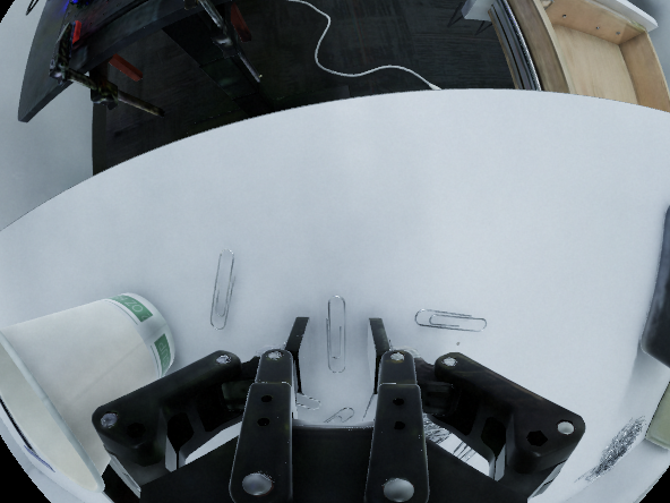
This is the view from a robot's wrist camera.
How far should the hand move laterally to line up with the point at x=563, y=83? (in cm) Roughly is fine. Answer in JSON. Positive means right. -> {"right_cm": 25}
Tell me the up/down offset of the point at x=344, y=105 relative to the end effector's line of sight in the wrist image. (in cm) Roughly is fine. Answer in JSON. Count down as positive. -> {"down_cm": -12}
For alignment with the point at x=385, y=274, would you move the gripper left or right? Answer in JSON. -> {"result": "right"}
